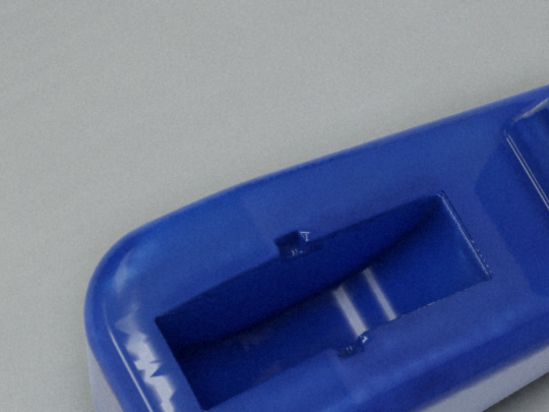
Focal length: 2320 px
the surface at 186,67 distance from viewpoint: 0.500 meters.
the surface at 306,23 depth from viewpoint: 0.503 meters.
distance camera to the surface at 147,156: 0.494 meters.
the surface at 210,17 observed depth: 0.504 meters.
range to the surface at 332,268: 0.465 meters.
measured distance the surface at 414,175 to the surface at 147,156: 0.068 meters.
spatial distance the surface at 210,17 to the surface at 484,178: 0.080 meters.
